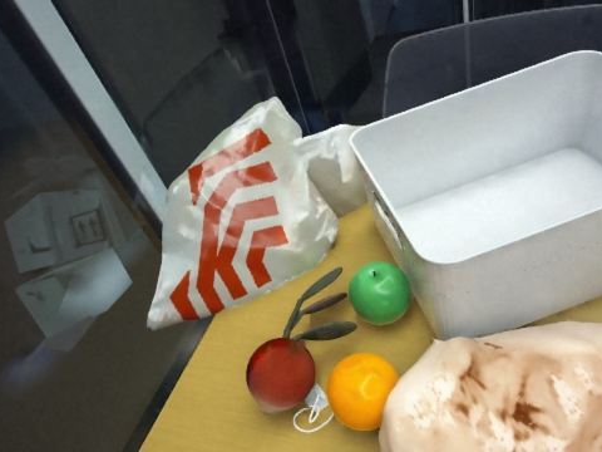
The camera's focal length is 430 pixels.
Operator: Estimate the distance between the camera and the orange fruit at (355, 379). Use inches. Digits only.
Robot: 16.9
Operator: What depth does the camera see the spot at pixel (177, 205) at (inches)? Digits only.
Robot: 25.2
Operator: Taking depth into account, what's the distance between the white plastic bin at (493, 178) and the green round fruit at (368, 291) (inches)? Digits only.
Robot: 13.3
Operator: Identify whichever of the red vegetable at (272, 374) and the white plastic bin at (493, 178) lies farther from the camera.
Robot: white plastic bin
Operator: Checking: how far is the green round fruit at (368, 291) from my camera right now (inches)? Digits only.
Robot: 19.9
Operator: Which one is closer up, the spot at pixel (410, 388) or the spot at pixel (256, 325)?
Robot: spot at pixel (410, 388)
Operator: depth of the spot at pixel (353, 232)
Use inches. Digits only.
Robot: 27.4
